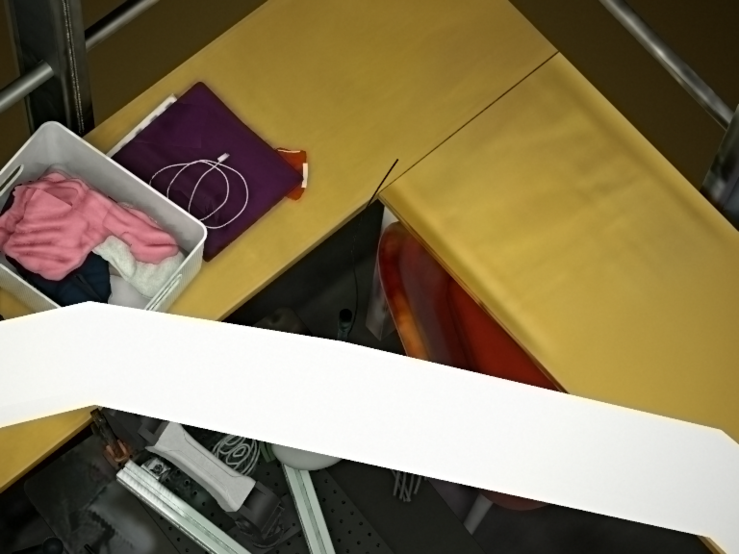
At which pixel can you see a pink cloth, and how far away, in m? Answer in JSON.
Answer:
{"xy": [36, 234], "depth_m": 4.286}

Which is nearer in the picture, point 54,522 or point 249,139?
point 54,522

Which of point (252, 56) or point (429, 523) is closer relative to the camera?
point (429, 523)

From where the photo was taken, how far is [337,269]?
5.281 metres

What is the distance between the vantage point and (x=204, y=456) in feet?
13.364

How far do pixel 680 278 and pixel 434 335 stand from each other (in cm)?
50.4

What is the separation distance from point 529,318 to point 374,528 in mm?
514

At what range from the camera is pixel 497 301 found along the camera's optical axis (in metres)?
4.462

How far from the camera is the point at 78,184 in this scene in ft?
14.149

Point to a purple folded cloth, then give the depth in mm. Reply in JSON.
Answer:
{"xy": [183, 130], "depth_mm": 4549}

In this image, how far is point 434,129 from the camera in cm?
459.4

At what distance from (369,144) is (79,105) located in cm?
56.7

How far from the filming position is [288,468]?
4245 mm

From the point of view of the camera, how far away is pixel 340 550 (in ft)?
13.898

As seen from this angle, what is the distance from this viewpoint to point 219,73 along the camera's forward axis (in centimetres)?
461.3

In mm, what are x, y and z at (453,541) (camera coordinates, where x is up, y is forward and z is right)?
(-483, 4270, 153)

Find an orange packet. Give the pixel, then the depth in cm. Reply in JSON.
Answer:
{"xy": [301, 166], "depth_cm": 454.0}

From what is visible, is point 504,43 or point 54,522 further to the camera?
point 504,43

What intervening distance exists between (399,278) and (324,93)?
0.419 meters

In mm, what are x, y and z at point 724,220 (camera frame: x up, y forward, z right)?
(109, 4555, 689)

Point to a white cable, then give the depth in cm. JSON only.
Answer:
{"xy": [224, 155], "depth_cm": 452.6}
